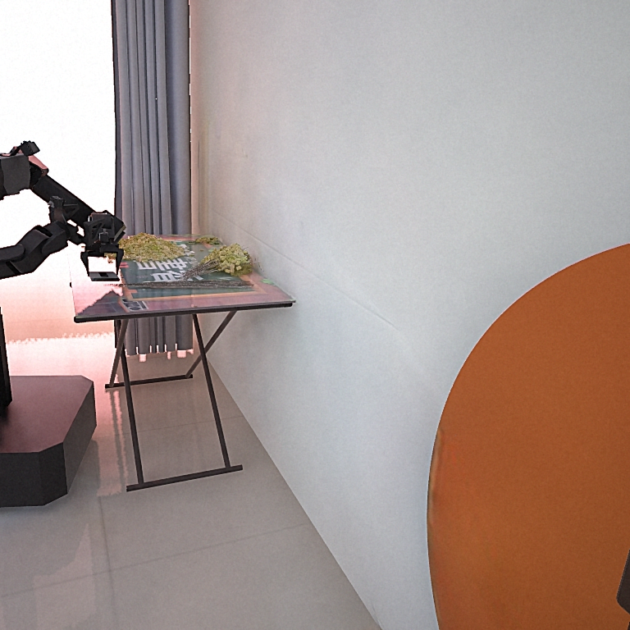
distance camera the point at column 578, row 466
Options: 3.0 feet | 1.2 feet | 1.8 feet | 4.8 feet
3.0 feet
Is the point at column 200, row 602 in excess of 3.2 feet from the lens?
Options: Yes | No
Yes
How long would a straight line from the point at column 200, row 602 to the point at column 187, row 89 be?
Options: 7.8 feet | 1.7 feet | 3.6 feet | 16.7 feet
7.8 feet
